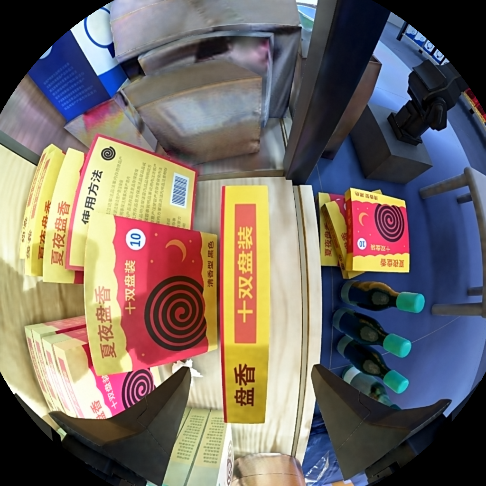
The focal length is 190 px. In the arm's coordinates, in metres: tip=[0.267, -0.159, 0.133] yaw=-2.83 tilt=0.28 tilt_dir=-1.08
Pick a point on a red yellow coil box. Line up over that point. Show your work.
Red yellow coil box: pixel (238, 228)
Where the gripper would land: (252, 323)
Gap right in the image: about -0.007 m
Gap up in the image: about 0.082 m
Image right, in the arm's axes = (cos(yaw), sin(yaw)) = (cos(-2.83), sin(-2.83)) = (-0.952, -0.307)
Image up, in the arm's axes = (-sin(yaw), cos(yaw)) = (0.307, -0.952)
Move = gap right * image right + gap up * image up = -0.007 * (-0.952, -0.307) + 0.082 * (0.307, -0.952) = (0.032, -0.076) m
Target = tip + move = (0.267, -0.159) + (0.032, -0.076) = (0.299, -0.235) m
Distance to move = sqrt(0.032^2 + (-0.076)^2) = 0.082 m
Lined up before the move (within 0.02 m)? 0.082 >= 0.02, so no
